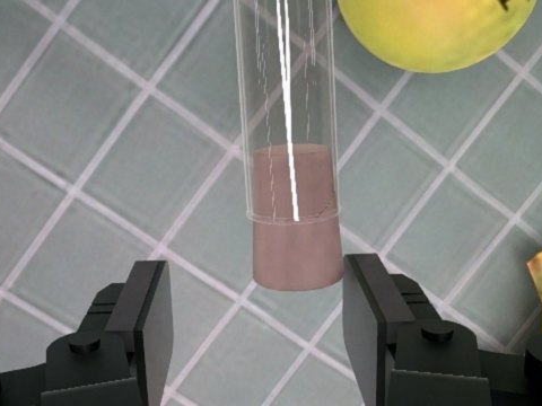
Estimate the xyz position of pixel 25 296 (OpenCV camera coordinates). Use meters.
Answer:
(-0.093, 0.035, 0.262)

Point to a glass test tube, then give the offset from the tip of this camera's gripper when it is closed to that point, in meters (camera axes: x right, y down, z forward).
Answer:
[295,108], offset (0.007, -0.040, -0.020)

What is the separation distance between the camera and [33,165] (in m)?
0.252

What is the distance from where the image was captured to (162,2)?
24.9 cm

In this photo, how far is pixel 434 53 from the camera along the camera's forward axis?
0.221 m

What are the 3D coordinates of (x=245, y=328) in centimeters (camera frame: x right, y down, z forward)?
(-1.0, 5.1, 28.5)

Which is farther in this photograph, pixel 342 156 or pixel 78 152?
pixel 342 156

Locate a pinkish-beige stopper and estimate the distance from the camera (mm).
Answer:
(298, 255), 138 mm

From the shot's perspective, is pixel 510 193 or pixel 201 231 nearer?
pixel 201 231

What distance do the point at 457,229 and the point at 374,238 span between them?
3.7 centimetres

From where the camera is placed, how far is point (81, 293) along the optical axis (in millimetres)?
267

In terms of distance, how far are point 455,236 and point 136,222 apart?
0.132 meters

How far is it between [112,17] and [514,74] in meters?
0.160

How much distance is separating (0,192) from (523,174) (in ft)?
0.685

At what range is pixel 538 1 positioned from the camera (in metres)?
0.282

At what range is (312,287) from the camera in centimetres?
14.0

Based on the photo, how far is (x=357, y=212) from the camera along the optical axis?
0.285 m

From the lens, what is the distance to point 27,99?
246mm

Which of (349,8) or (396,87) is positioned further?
(396,87)
